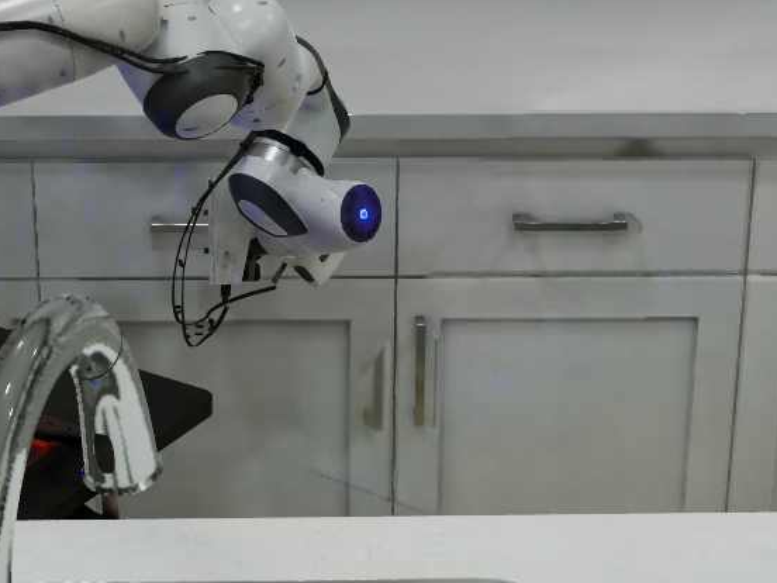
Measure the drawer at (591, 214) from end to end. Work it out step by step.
True span ≈ 47.3 cm
Edge pixels: (397, 216), (748, 214)
Apparent span = √((748 − 397)² + (216 − 214)²) = 351 px
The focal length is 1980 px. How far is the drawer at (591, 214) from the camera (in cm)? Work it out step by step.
Depth = focal length × true span ÷ apparent span = 1980 × 47.3 ÷ 351 = 266.8 cm
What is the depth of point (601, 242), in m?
2.665
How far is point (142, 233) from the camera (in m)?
2.640
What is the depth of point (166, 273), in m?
2.662
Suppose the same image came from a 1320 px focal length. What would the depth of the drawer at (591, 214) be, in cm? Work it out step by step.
Depth = focal length × true span ÷ apparent span = 1320 × 47.3 ÷ 351 = 177.9 cm
